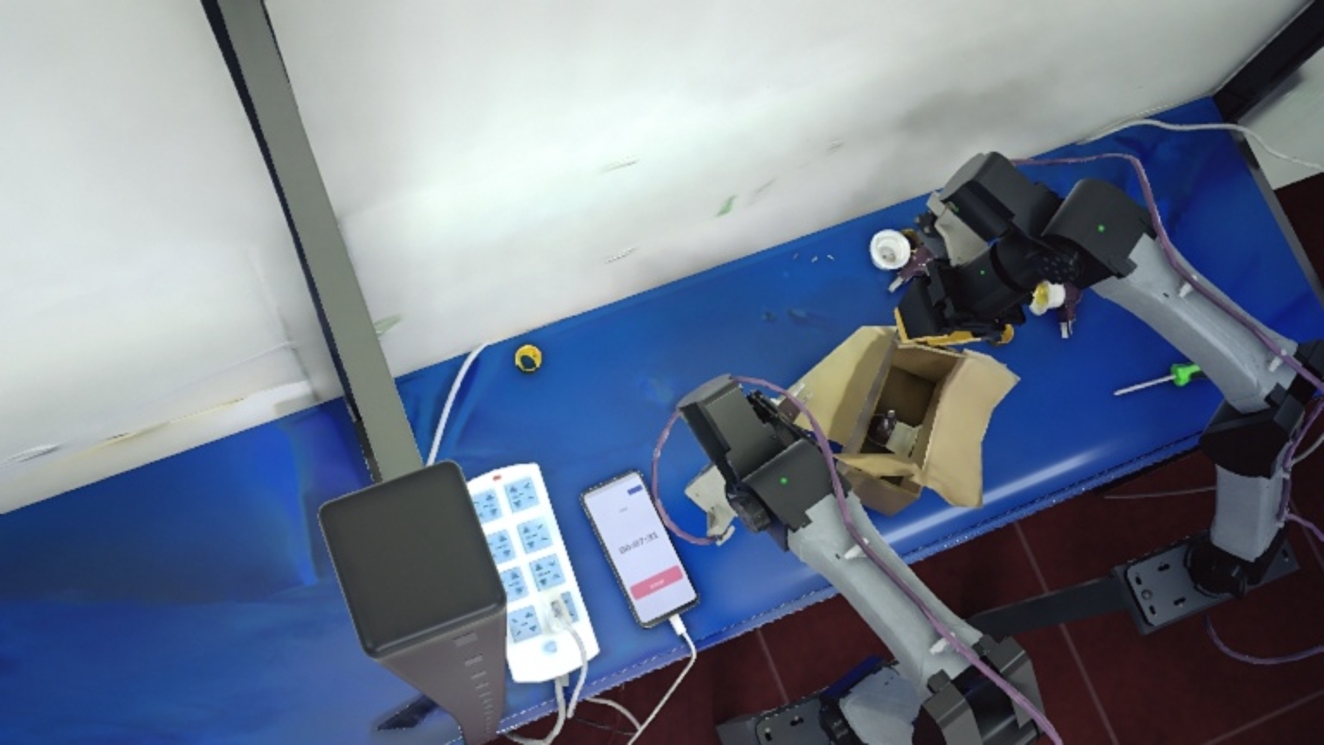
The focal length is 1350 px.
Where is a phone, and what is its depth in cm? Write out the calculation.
Location: (642, 538)
Edge pixels: (608, 481), (672, 617)
Span in the image = √((672 − 608)² + (617 − 481)²) = 150 px
Real span ≈ 16.5 cm
Depth = focal length × real span ÷ span in the image = 1350 × 16.5 ÷ 150 = 148.5 cm
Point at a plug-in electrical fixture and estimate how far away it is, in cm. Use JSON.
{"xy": [899, 438], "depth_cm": 152.7}
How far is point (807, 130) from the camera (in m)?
1.292
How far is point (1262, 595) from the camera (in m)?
2.390
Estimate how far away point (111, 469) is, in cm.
144.5
